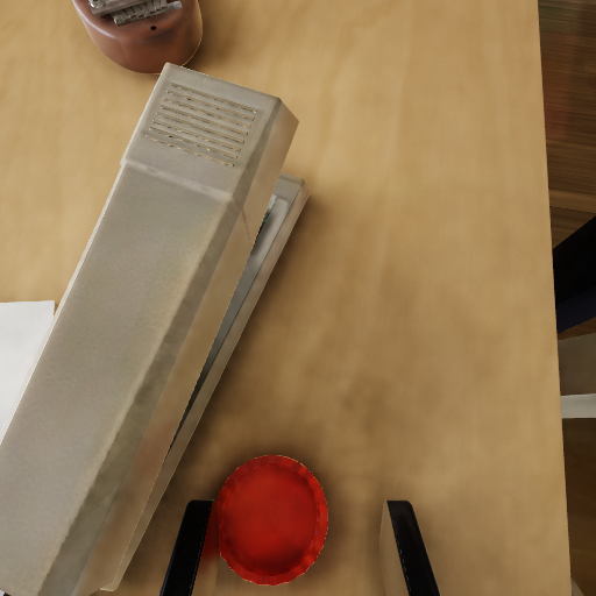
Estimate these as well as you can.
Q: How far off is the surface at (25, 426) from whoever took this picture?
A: 8.1 cm.
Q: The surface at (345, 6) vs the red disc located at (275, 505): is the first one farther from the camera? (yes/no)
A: Yes.
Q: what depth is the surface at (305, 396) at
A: 12.7 cm.
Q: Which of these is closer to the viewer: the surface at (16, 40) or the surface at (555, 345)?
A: The surface at (555, 345).
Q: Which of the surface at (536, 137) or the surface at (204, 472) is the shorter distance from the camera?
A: The surface at (204, 472).
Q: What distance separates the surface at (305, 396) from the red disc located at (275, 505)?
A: 3.3 cm.
